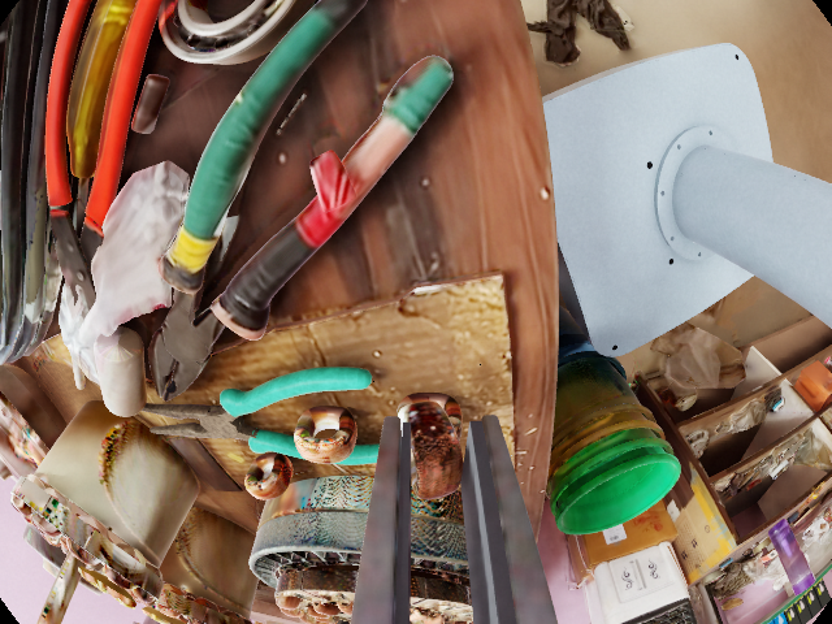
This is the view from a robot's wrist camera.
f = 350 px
Relative to where the gripper currently aims, the pliers @ (237,146) lie 60 mm left and 80 mm up.
The fingertips would draw level with the pliers @ (237,146) after a forward move of 39 mm.
